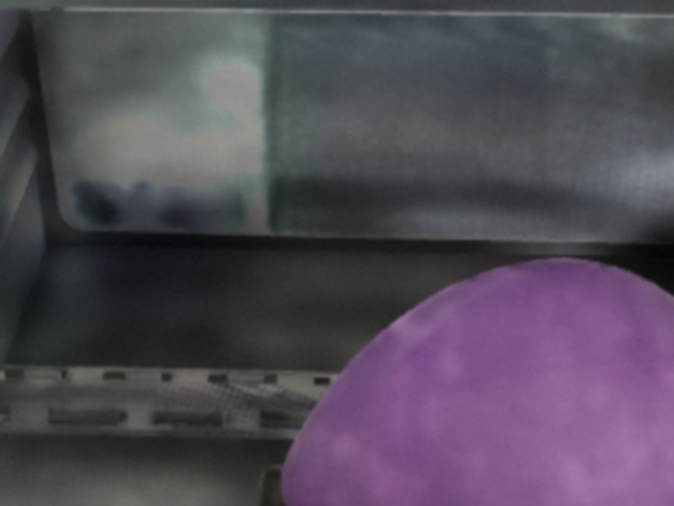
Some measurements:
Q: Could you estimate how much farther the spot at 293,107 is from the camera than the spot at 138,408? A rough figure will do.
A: 5cm
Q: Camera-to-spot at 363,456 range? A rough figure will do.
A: 14cm
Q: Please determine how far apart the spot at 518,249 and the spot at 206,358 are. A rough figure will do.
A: 11cm
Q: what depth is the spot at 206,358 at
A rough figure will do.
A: 33cm
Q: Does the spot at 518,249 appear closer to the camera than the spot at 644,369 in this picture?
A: no
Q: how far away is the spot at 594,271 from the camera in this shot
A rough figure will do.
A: 16cm
